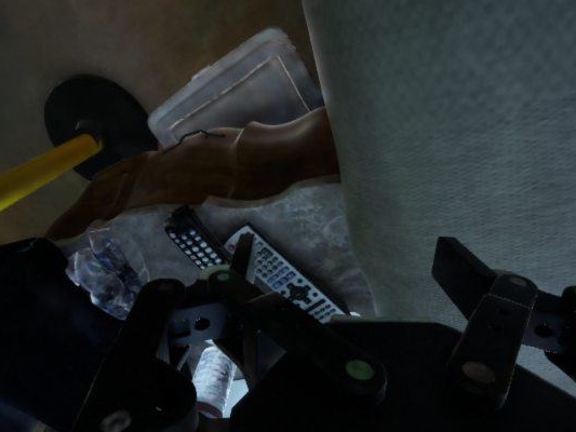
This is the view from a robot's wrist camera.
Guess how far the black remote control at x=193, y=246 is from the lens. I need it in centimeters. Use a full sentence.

Along the camera's viewing axis, the black remote control at x=193, y=246 is 40.1 cm out.

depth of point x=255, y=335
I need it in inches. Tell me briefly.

The camera sees point x=255, y=335 at a depth of 3.7 in.

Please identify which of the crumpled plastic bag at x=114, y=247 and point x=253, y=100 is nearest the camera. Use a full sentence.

The nearer to the camera, of the crumpled plastic bag at x=114, y=247 and point x=253, y=100, is the crumpled plastic bag at x=114, y=247.

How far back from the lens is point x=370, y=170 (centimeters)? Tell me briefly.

The z-distance from the camera to point x=370, y=170 is 22.4 cm.

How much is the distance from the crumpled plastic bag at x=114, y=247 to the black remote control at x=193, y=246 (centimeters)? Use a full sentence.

In the real scene, the crumpled plastic bag at x=114, y=247 and the black remote control at x=193, y=246 are separated by 10.2 cm, point to point.

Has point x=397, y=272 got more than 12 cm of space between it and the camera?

Yes.

